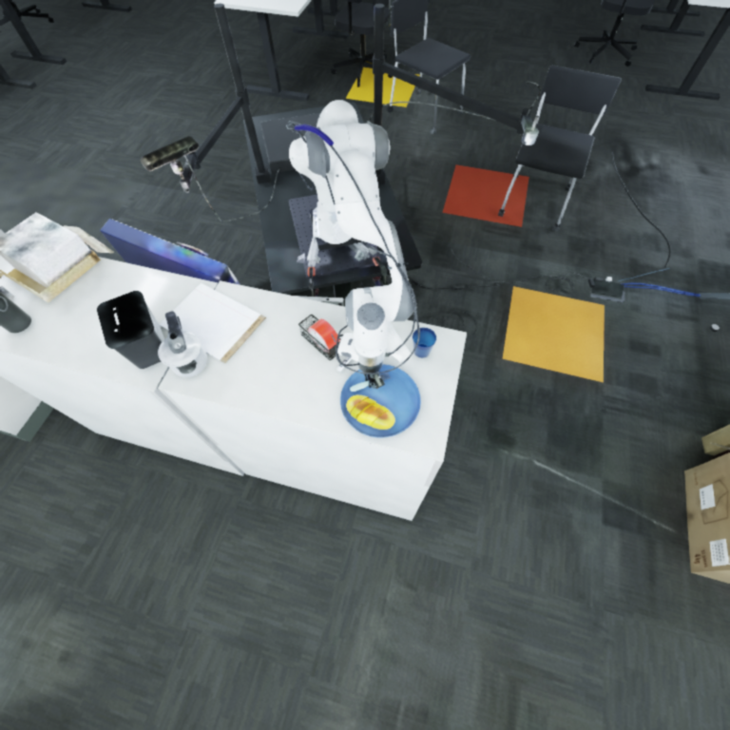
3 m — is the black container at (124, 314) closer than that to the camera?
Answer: yes
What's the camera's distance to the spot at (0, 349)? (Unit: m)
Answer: about 1.39 m
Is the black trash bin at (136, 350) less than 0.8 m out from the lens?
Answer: no
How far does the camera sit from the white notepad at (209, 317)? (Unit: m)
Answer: about 1.44 m
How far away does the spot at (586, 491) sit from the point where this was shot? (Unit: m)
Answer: about 2.16 m
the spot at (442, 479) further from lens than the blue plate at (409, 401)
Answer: yes
